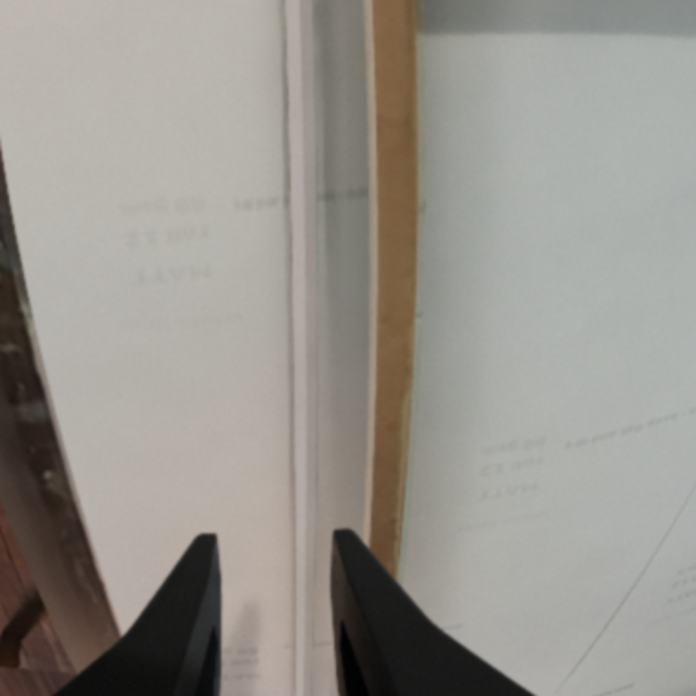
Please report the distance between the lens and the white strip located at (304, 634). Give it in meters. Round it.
0.18 meters

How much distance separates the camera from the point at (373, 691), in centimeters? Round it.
7 centimeters

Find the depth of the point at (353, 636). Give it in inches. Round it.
3 inches

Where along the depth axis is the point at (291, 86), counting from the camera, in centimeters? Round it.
11 centimeters

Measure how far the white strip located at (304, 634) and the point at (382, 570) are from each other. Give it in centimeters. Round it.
11 centimeters

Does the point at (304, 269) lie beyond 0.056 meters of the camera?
Yes

